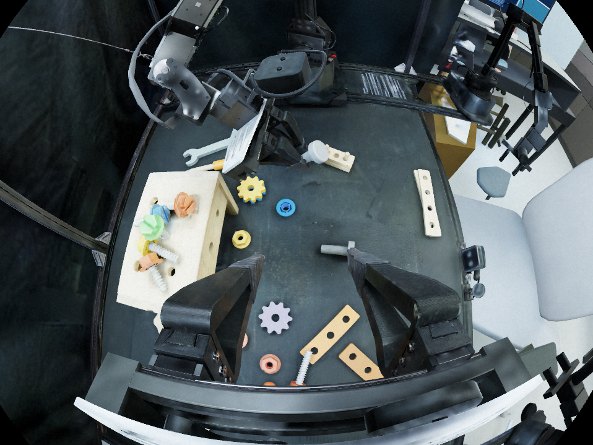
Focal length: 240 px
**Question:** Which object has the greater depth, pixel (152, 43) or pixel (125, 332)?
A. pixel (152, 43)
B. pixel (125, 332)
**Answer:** A

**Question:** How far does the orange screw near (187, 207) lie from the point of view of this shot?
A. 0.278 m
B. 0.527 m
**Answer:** A

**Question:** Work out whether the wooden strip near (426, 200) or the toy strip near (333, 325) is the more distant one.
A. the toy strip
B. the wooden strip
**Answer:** B

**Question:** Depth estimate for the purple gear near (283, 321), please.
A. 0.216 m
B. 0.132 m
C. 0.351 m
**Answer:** C

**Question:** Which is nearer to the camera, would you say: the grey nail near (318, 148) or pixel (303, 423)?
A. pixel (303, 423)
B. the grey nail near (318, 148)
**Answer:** A

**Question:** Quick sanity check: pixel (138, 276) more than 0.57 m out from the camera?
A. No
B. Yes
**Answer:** A

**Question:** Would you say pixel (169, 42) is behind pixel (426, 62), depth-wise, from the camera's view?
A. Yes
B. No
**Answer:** B

